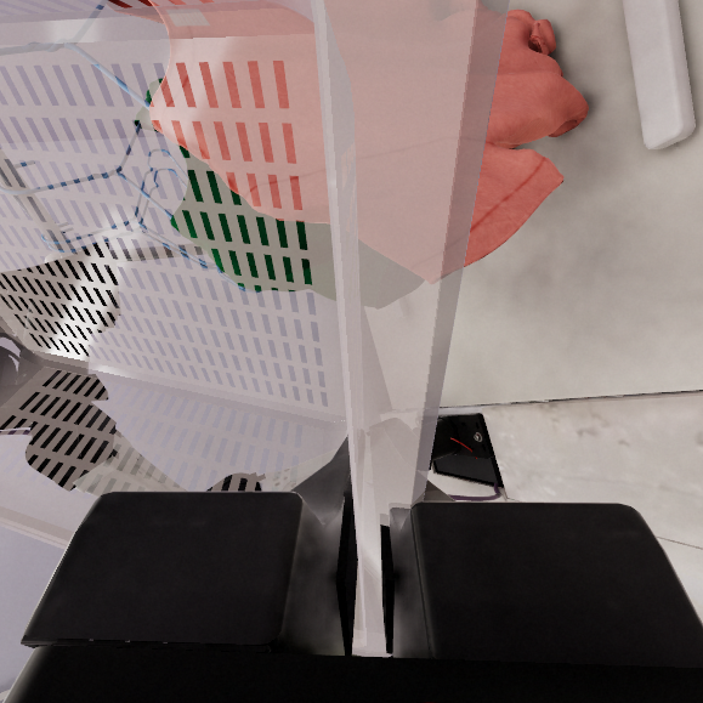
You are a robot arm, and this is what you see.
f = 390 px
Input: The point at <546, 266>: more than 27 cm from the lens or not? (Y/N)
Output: Y
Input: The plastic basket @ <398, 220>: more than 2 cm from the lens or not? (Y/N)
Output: Y
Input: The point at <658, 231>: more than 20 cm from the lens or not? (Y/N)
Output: Y
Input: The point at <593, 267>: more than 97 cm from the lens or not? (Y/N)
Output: N
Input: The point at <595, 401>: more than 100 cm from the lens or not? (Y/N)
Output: N
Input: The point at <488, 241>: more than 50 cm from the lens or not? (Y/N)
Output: N
